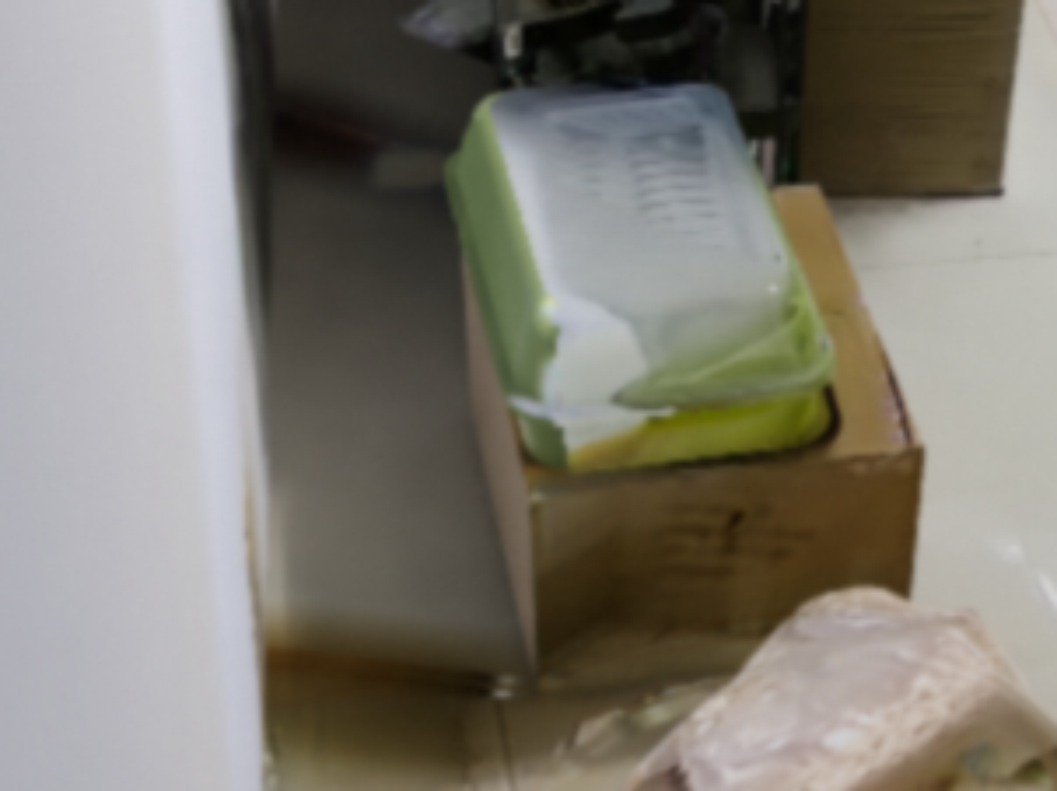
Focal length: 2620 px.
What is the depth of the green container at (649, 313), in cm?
211.3
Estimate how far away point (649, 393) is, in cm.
204.3
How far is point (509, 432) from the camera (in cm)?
215.5
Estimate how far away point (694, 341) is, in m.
2.030
